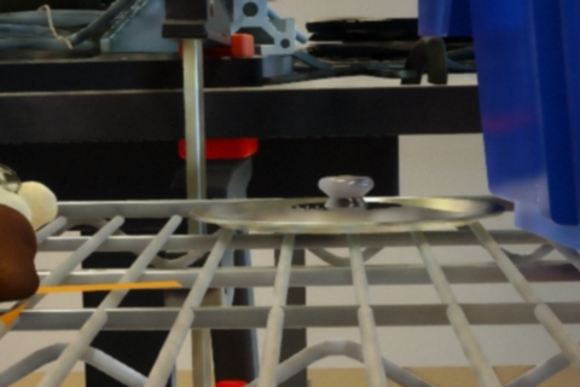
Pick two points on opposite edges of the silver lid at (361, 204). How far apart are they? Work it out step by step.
Real size ≈ 8.8 cm
Edge pixels: (223, 204), (495, 204)
Size in the image = 495 − 223 = 272 px
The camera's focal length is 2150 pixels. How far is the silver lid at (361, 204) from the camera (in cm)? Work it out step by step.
Depth = focal length × real size ÷ size in the image = 2150 × 8.8 ÷ 272 = 69.6 cm
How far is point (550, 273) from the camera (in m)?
0.591
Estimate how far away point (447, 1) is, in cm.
64.4
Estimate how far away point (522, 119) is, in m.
0.625
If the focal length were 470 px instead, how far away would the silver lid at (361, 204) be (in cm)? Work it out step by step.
Depth = focal length × real size ÷ size in the image = 470 × 8.8 ÷ 272 = 15.2 cm
